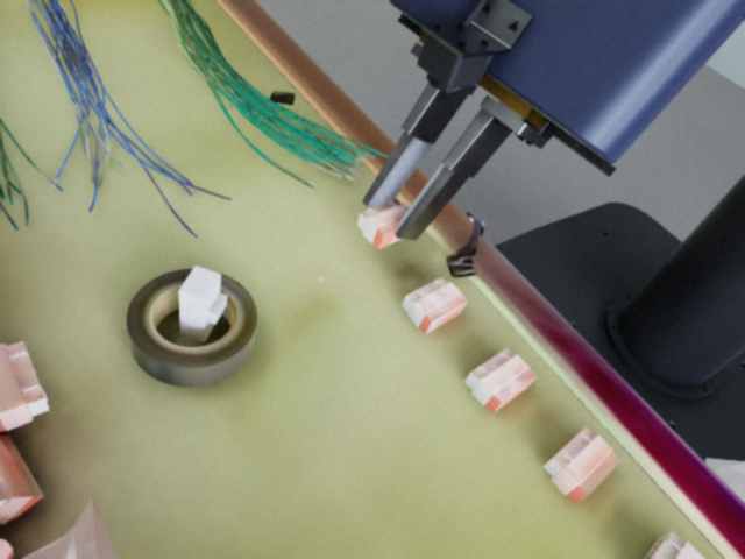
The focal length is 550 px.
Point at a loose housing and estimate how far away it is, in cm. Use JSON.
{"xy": [378, 228], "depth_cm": 31.4}
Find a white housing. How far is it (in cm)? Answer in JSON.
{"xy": [194, 301], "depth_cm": 24.9}
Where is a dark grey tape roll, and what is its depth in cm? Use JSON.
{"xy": [177, 361], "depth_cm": 24.3}
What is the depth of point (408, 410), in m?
0.272
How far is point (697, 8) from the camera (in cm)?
22.2
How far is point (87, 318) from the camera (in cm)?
26.5
